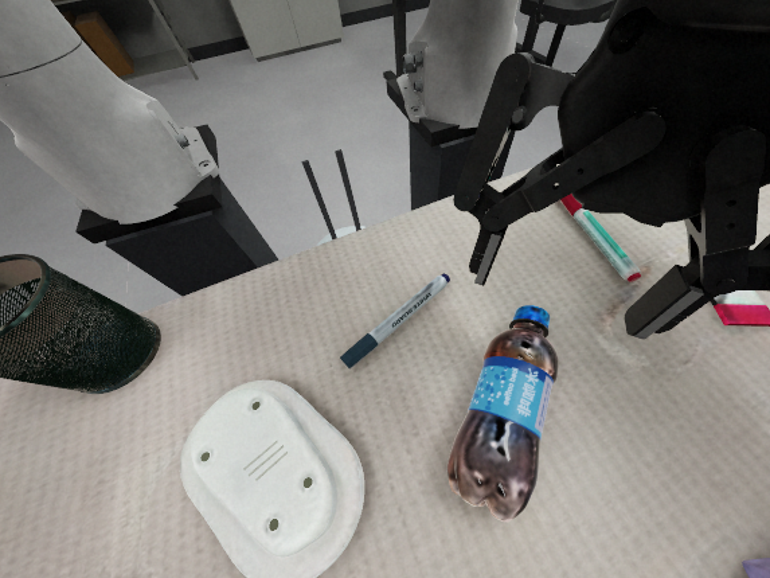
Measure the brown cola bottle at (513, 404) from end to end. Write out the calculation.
True span ≈ 14.2 cm
Opposite edges: (480, 506), (541, 323)
Apparent span = √((541 - 480)² + (506 - 323)²) = 193 px
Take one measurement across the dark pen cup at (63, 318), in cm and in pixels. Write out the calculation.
True span ≈ 9.1 cm
Opposite edges: (52, 386), (71, 278)
Apparent span = √((71 - 52)² + (386 - 278)²) = 110 px
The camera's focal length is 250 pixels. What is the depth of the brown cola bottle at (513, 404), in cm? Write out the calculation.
Distance from the camera = focal length · true span / apparent span = 250 · 14.2 / 193 = 18.4 cm
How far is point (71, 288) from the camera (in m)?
0.199
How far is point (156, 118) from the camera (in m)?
0.304
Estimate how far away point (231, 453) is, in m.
0.189
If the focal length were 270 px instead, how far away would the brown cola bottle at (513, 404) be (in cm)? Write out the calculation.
Distance from the camera = focal length · true span / apparent span = 270 · 14.2 / 193 = 19.9 cm
